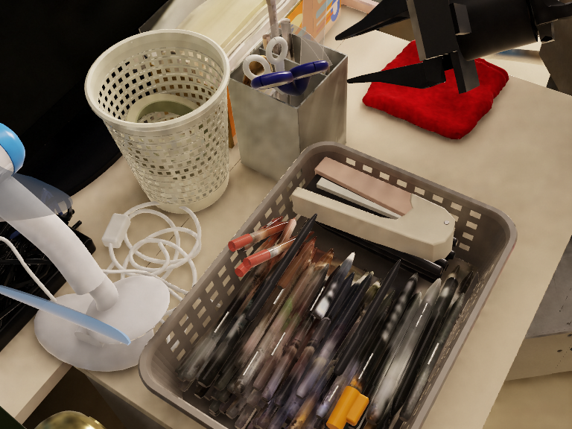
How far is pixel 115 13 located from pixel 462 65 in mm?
401

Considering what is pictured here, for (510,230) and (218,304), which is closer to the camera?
(510,230)

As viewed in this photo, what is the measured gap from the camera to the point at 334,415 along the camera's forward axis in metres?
0.502

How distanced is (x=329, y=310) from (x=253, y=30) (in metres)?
0.347

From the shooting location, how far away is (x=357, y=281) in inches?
23.60

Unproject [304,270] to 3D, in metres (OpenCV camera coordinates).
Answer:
(0.017, 0.053, 0.609)

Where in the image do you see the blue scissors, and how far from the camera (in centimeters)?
(286,83), 60.3 centimeters

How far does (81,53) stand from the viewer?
0.690m

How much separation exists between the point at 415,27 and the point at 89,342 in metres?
0.388

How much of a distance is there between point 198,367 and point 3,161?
22.7 centimetres

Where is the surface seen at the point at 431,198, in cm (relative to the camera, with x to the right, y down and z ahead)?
(13.9, -1.5, 62.1)

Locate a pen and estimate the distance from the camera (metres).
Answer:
(408,383), 0.524 metres

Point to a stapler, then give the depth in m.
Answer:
(342,194), 0.626 m

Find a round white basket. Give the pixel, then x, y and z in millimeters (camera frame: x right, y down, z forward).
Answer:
[196, 194], at (-93, -21, 676)

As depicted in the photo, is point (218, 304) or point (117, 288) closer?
point (117, 288)

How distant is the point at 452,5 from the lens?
43.2 cm

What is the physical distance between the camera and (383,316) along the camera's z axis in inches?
22.18

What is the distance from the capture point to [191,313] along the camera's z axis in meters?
0.562

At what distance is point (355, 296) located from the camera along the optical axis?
57.5cm

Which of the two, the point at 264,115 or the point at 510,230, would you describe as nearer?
the point at 510,230

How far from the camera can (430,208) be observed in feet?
1.991
